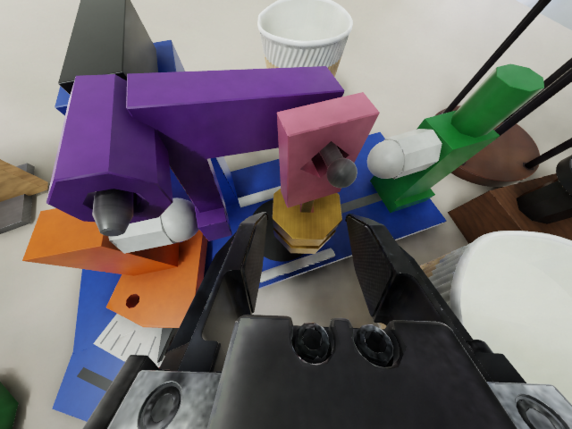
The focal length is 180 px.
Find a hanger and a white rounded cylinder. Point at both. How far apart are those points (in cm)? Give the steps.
Hanger: at (309, 173), depth ≈ 6.1 cm
White rounded cylinder: at (409, 152), depth ≈ 9.5 cm
Offset in the image plane ≈ 5.9 cm
Depth offset = 9.5 − 6.1 = 3.4 cm
Straight-line distance = √(offset in the image plane² + depth offset²) = √(5.9² + 3.4²) = 6.8 cm
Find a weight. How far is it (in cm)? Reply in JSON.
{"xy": [313, 248], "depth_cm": 10.1}
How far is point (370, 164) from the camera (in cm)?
10.5
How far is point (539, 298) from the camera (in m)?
0.086
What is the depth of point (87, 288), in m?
0.130
